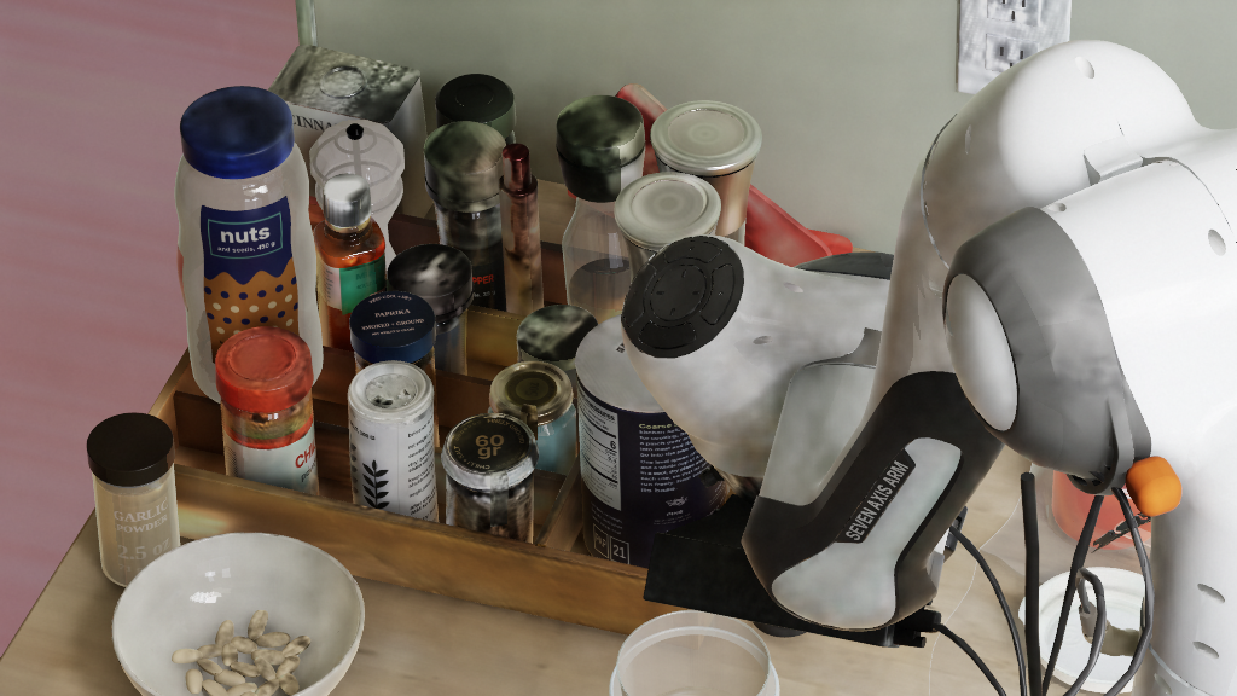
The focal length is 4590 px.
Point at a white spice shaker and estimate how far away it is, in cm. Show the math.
Pixel: (399, 430)
Opposite edges: (349, 444), (433, 440)
Apparent span = √((433 - 349)² + (444 - 440)²) = 84 px
Real span ≈ 4.9 cm
Distance = focal length · real span / apparent span = 4590 · 4.9 / 84 = 267.8 cm
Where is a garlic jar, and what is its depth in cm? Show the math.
Pixel: (139, 483)
Opposite edges: (95, 503), (176, 493)
Apparent span = √((176 - 95)² + (503 - 493)²) = 82 px
Real span ≈ 4.7 cm
Distance = focal length · real span / apparent span = 4590 · 4.7 / 82 = 263.1 cm
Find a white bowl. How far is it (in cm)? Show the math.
Pixel: (265, 567)
Opposite edges: (113, 613), (364, 613)
Apparent span = 364 - 113 = 251 px
Real span ≈ 14.3 cm
Distance = focal length · real span / apparent span = 4590 · 14.3 / 251 = 261.5 cm
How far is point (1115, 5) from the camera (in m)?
2.730
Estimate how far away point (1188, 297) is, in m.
1.870
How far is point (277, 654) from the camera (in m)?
2.649
